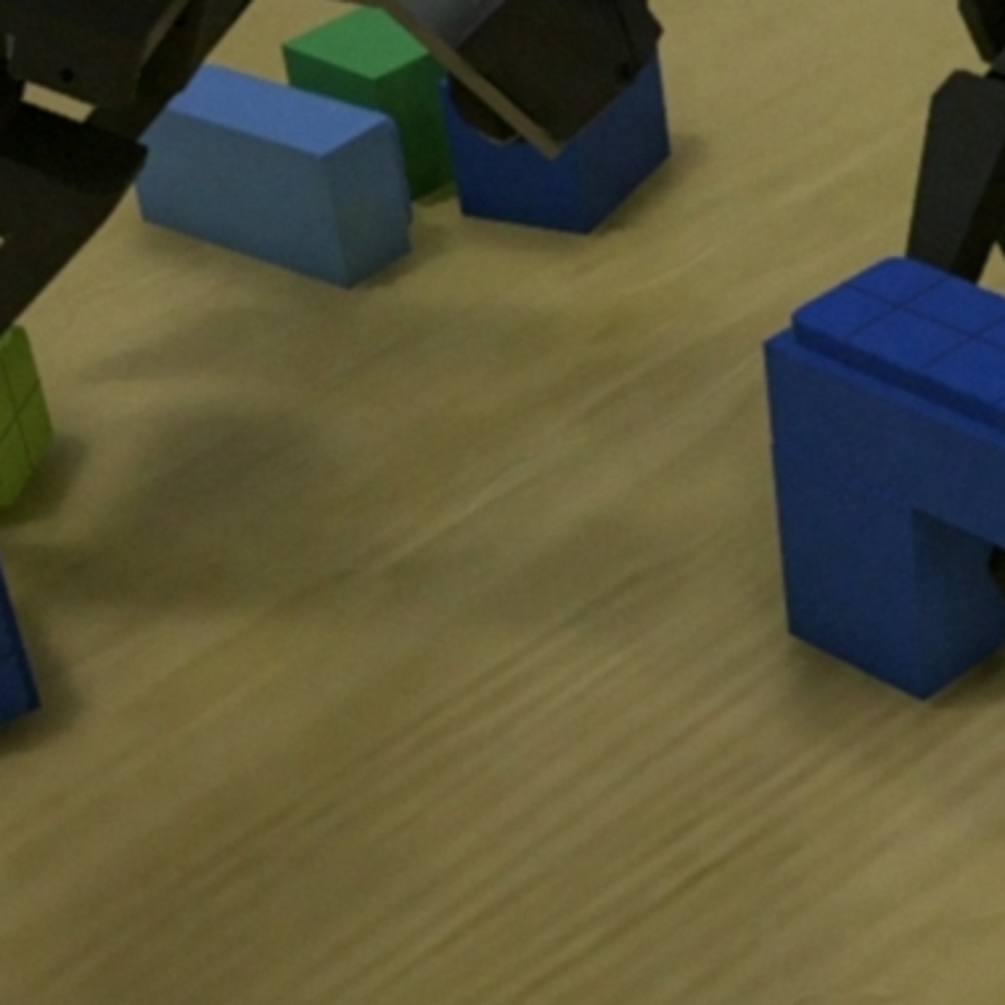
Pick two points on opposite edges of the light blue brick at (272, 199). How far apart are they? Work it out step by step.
True span ≈ 3.8 cm
Edges: (253, 259), (309, 92)
Span in the image = √((309 - 253)² + (259 - 92)²) = 176 px
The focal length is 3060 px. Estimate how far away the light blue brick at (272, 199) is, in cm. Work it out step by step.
Depth = focal length · true span / span in the image = 3060 · 3.8 / 176 = 66.1 cm
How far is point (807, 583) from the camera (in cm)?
51.4
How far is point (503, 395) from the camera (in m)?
0.600
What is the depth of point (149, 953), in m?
0.471
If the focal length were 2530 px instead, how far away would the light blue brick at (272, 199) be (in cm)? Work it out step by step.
Depth = focal length · true span / span in the image = 2530 · 3.8 / 176 = 54.6 cm
